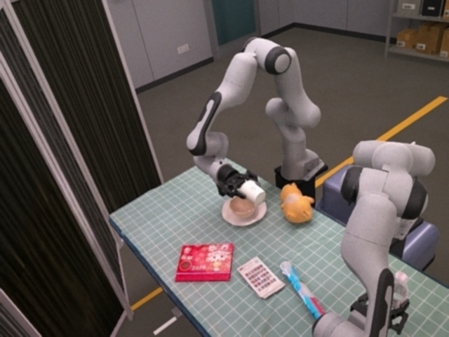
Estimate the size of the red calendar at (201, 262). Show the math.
Real size: about 21.6 cm
Edges: (178, 263), (232, 262)
Size in the image = sqrt((232 - 178)^2 + (263 - 262)^2) = 54 px
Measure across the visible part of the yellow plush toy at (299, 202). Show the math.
Real size: about 13.0 cm
Edges: (282, 202), (313, 202)
Size in the image = 313 - 282 = 31 px
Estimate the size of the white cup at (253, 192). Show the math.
Real size: about 9.8 cm
Edges: (243, 183), (263, 202)
Size in the image = sqrt((263 - 243)^2 + (202 - 183)^2) = 28 px
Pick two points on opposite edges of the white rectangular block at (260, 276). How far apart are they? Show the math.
Real size: about 9.8 cm
Edges: (250, 286), (269, 269)
Size in the image = sqrt((269 - 250)^2 + (286 - 269)^2) = 25 px
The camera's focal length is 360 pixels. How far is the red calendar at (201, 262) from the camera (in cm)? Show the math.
Distance from the camera = focal length * real size / size in the image = 360 * 21.6 / 54 = 144.0 cm
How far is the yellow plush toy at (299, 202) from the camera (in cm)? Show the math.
Distance from the camera = focal length * real size / size in the image = 360 * 13.0 / 31 = 151.0 cm
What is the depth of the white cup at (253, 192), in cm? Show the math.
Distance from the camera = focal length * real size / size in the image = 360 * 9.8 / 28 = 126.0 cm
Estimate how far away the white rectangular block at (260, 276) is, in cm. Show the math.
Distance from the camera = focal length * real size / size in the image = 360 * 9.8 / 25 = 141.1 cm
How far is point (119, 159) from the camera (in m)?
2.421
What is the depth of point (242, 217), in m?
1.620
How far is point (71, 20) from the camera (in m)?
1.917
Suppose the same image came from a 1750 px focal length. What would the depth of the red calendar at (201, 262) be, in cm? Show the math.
Distance from the camera = focal length * real size / size in the image = 1750 * 21.6 / 54 = 700.0 cm
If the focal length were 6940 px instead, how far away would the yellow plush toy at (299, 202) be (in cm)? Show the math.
Distance from the camera = focal length * real size / size in the image = 6940 * 13.0 / 31 = 2910.3 cm
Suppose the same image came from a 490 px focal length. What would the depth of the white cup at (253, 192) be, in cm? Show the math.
Distance from the camera = focal length * real size / size in the image = 490 * 9.8 / 28 = 171.5 cm
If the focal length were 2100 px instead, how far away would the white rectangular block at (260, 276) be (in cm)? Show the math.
Distance from the camera = focal length * real size / size in the image = 2100 * 9.8 / 25 = 823.2 cm
